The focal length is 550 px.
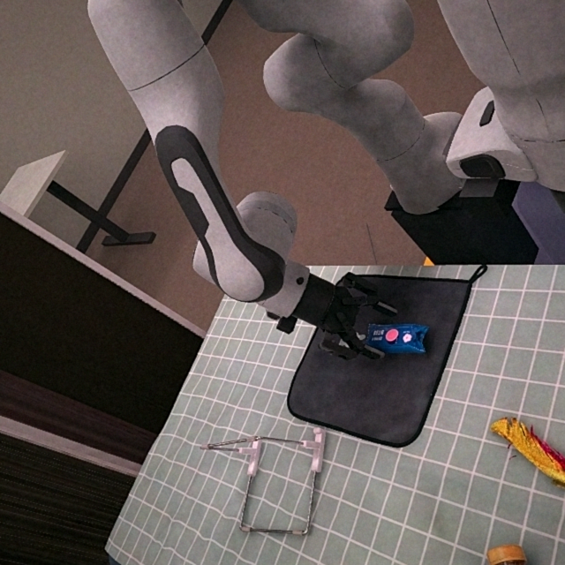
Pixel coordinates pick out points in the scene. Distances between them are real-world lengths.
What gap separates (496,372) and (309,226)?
179.3 centimetres

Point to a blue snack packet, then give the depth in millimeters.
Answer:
(405, 341), 871 millimeters

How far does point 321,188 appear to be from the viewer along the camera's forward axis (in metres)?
2.625

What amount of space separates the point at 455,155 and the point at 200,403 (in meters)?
0.920

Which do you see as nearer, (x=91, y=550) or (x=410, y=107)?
(x=410, y=107)

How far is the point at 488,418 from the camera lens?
76.4cm

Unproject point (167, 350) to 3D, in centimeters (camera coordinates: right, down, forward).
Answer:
(-36.2, 21.2, 174.5)

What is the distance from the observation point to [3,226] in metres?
1.410

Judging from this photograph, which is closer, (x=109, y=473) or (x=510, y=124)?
(x=510, y=124)

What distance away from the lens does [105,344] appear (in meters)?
1.597

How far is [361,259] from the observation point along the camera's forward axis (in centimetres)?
220.2

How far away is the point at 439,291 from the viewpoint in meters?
0.926

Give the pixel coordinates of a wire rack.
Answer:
(317, 466)

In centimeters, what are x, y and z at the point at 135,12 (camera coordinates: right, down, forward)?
(-15.9, -29.2, 60.0)

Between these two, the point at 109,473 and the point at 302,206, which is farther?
the point at 302,206

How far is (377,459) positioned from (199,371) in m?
0.519

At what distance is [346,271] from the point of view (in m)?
1.100

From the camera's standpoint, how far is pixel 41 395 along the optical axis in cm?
145.7

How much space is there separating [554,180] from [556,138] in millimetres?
39
